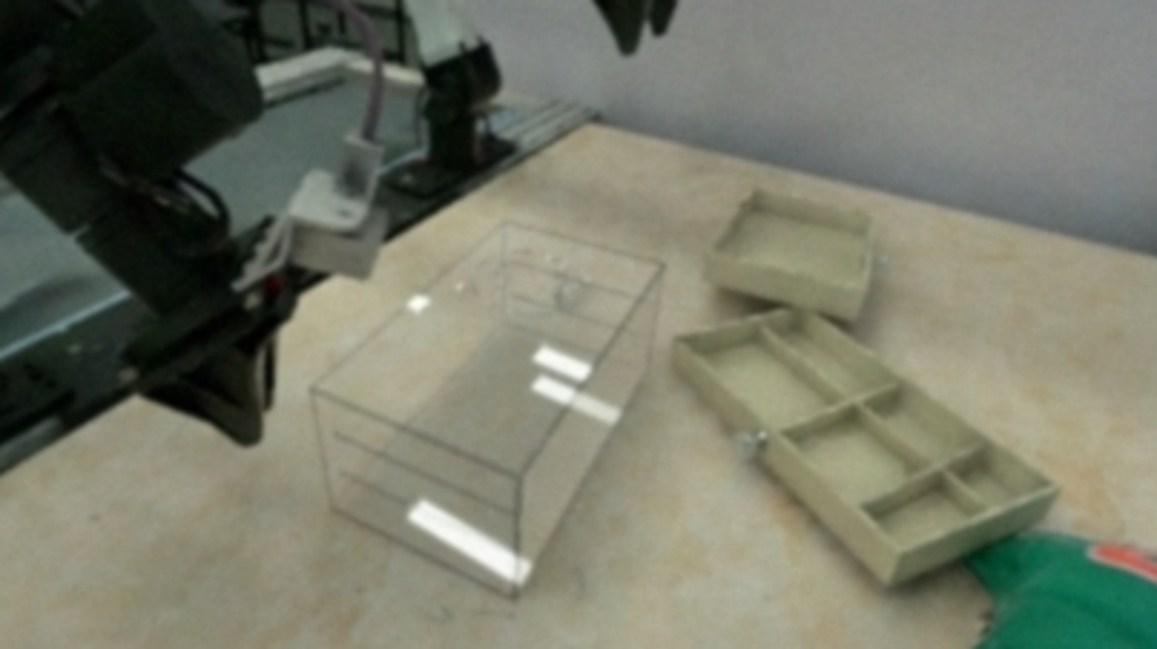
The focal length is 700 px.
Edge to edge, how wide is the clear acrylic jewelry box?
About 17.4 centimeters
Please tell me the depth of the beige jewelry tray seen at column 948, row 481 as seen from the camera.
About 44.7 centimeters
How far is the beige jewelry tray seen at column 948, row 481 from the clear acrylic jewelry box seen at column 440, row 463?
About 32.7 centimeters
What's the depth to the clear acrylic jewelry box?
About 37.2 centimeters
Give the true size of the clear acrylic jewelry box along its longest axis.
About 25.0 centimeters
